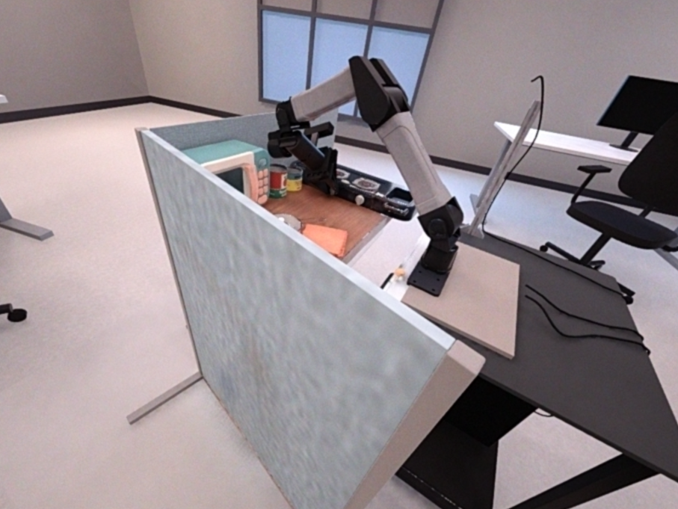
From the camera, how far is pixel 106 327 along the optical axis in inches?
45.77

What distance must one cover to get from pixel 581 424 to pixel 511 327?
0.163 meters

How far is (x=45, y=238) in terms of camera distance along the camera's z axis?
1.529 metres

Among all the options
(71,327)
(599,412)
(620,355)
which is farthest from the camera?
(71,327)

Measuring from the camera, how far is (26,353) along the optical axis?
3.339 ft

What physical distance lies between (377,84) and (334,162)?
29.9 centimetres

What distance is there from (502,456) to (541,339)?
0.788 m

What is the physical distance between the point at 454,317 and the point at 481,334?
52mm

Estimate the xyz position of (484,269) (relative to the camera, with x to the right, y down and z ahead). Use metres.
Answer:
(0.341, 0.033, 0.677)

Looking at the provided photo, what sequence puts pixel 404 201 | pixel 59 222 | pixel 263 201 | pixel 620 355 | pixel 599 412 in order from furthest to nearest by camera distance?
pixel 59 222
pixel 404 201
pixel 263 201
pixel 620 355
pixel 599 412

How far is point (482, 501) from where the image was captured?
0.763m

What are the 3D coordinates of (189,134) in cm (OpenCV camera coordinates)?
(-33.8, -27.0, 61.2)

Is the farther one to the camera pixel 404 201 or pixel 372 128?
pixel 404 201

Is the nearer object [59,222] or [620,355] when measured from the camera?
[620,355]

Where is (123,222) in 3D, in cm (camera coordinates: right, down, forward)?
(-143.3, -21.9, 178.0)

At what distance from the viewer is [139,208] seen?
1942 mm

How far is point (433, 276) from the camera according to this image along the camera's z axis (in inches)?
24.09

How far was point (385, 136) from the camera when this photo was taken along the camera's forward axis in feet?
1.836

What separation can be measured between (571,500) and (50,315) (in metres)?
1.815

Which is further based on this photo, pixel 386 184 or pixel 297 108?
pixel 386 184

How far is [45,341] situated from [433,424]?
1.523m

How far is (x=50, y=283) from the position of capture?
129.6 centimetres

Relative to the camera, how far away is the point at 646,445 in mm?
404
